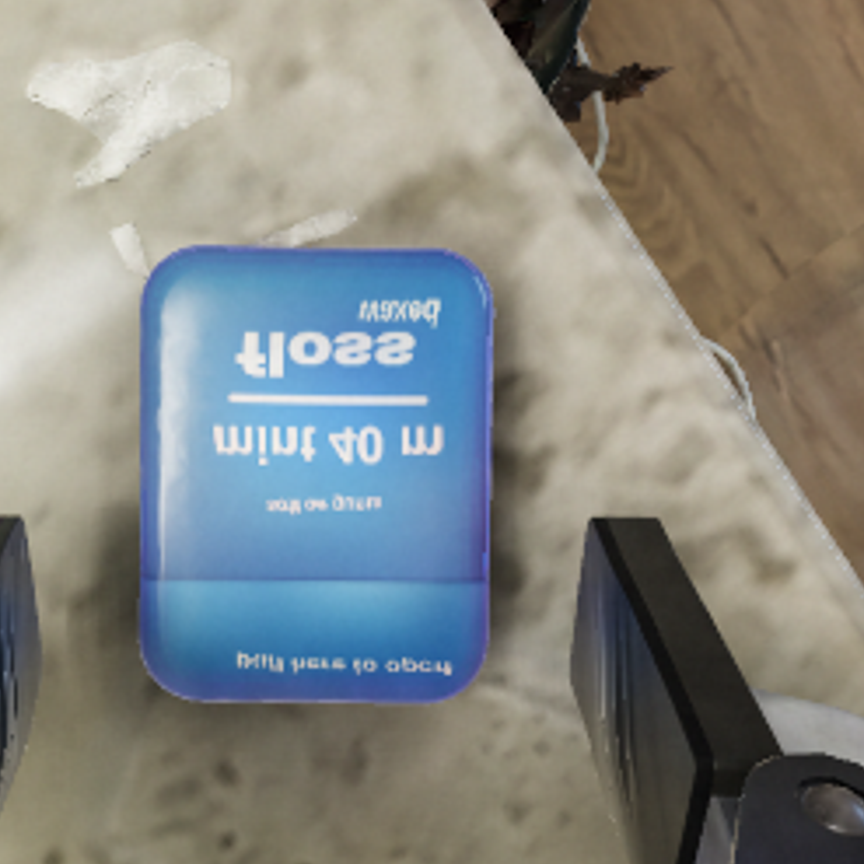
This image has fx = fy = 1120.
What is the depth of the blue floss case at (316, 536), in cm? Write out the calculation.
Physical size ~ 5.0 cm
Edge pixels: (316, 249), (316, 703)
Size in pixels = 703 - 249 = 454 px
Depth = focal length * physical size / size in pixels = 1120 * 5.0 / 454 = 12.3 cm
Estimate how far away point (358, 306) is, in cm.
12.3
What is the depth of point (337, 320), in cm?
12.3
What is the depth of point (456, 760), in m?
0.142
